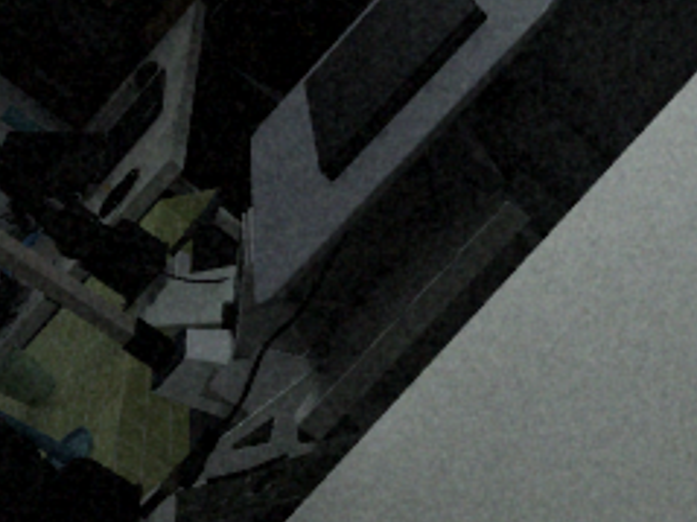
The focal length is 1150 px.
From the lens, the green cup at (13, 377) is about 1.79 m away.
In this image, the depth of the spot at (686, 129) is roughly 0.83 m.
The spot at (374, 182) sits 1.08 m from the camera.
